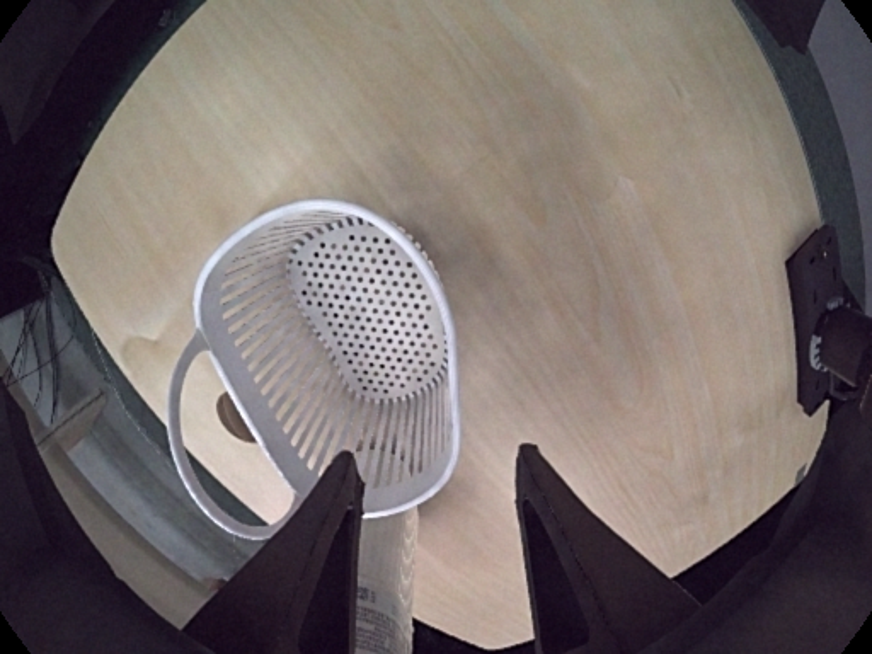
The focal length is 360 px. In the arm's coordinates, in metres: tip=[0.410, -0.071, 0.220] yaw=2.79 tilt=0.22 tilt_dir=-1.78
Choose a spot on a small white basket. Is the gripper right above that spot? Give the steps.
Small white basket: pixel (225, 353)
Going straight down, the gripper lands at: (438, 322)
Gap right in the image ≈ -0.089 m
Gap up in the image ≈ 0.017 m (measured in the arm's xy plane; from this camera angle, the point appears below the landing spot)
Image right, in the arm's axes = (cos(yaw), sin(yaw)) = (cos(2.79), sin(2.79)) = (-0.939, 0.344)
Image up, in the arm's axes = (-sin(yaw), cos(yaw)) = (-0.344, -0.939)
Move = gap right · image right + gap up · image up = -0.089 · (-0.939, 0.344) + 0.017 · (-0.344, -0.939) = (0.078, -0.047) m
Target = tip + move = (0.410, -0.071) + (0.078, -0.047) = (0.488, -0.118) m
Distance to move = √(0.078² + (-0.047)²) = 0.091 m
Lined up (within 0.02 m)? 0.091 ≥ 0.02, so no
